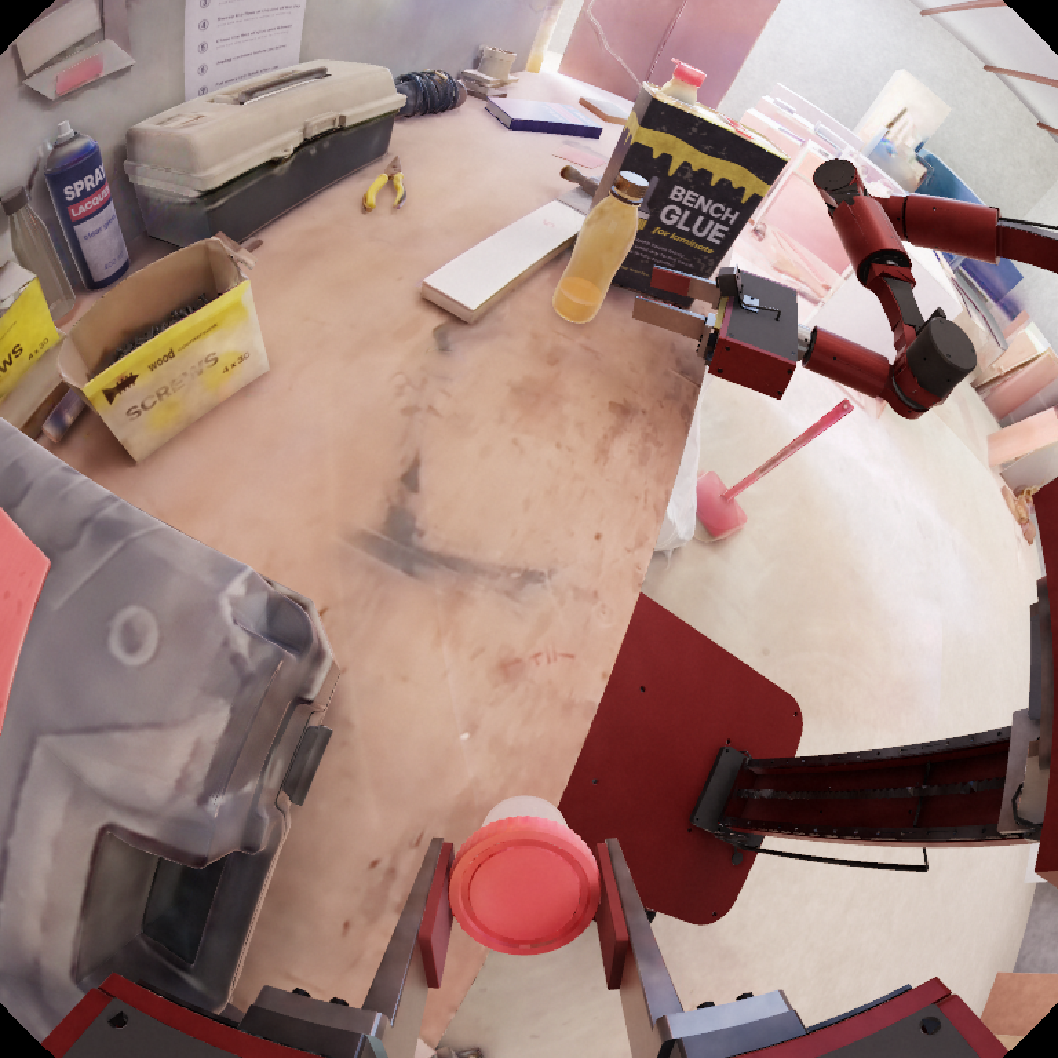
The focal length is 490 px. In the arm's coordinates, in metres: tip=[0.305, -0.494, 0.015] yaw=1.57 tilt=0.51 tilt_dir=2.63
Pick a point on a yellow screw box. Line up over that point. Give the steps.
Yellow screw box: at (135, 394)
Where the gripper would land: (495, 843)
Offset right in the image: about -0.262 m
Offset up in the image: about 0.241 m
Image right, in the arm's axes = (cos(yaw), sin(yaw)) = (cos(1.57), sin(1.57)) = (0.001, 1.000)
Image up, in the arm's axes = (-sin(yaw), cos(yaw)) = (-1.000, 0.001)
Move = offset right * image right + offset up * image up = -0.262 * (0.001, 1.000) + 0.241 * (-1.000, 0.001) = (-0.241, -0.262) m
Goal = tip + move = (0.305, -0.494) + (-0.241, -0.262) = (0.064, -0.756) m
Distance to move = sqrt((-0.241)^2 + (-0.262)^2) = 0.356 m
Lined up already (within 0.02 m)? 0.356 >= 0.02, so no
